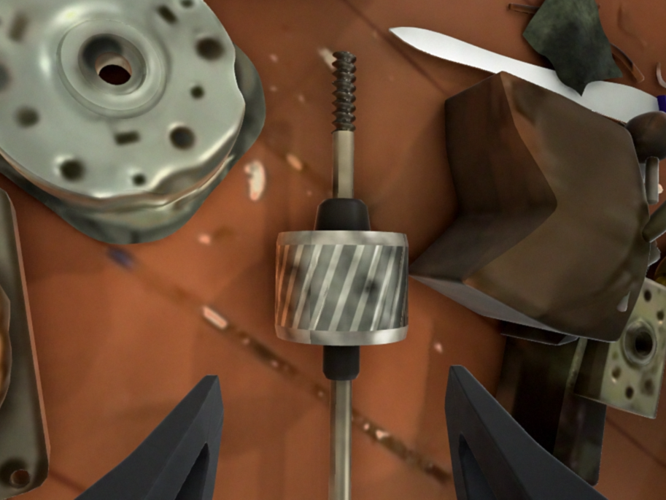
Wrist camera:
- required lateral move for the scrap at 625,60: right
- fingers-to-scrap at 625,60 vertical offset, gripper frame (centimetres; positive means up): 4.2
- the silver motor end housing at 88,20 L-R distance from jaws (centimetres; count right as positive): -6.6
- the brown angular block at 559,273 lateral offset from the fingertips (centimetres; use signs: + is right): 6.7
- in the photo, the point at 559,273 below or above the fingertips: above
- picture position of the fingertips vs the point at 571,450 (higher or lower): higher
